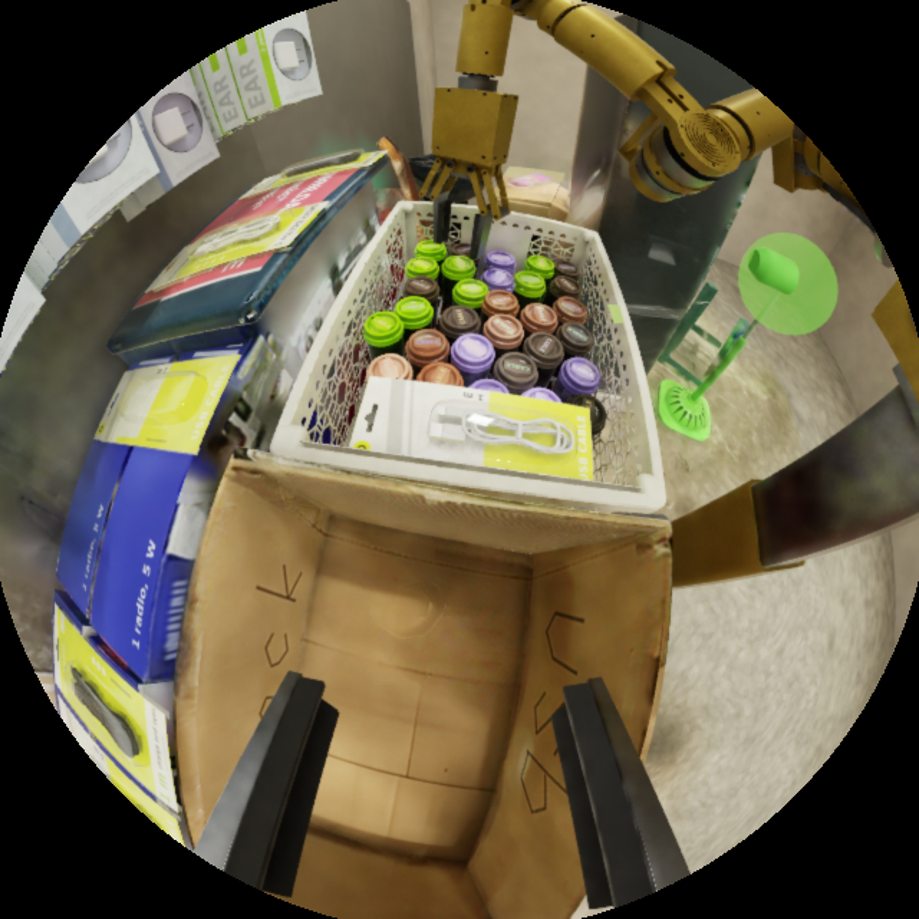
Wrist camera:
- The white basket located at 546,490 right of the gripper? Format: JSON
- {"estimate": true}
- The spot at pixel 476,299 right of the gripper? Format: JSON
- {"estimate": true}
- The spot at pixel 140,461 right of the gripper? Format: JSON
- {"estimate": false}
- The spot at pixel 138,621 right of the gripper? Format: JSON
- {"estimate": false}
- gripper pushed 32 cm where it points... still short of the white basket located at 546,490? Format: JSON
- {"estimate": false}
